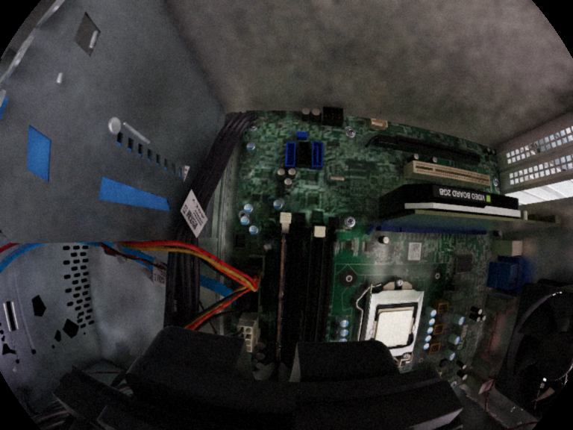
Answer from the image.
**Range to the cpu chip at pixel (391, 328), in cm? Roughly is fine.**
About 14 cm.

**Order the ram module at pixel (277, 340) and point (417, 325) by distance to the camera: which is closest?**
The ram module at pixel (277, 340).

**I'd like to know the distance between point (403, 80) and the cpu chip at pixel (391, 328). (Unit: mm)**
About 165 mm.

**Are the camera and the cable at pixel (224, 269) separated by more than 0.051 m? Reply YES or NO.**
YES.

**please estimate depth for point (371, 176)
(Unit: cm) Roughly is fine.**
About 15 cm.

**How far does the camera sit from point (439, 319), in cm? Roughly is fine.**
About 14 cm.

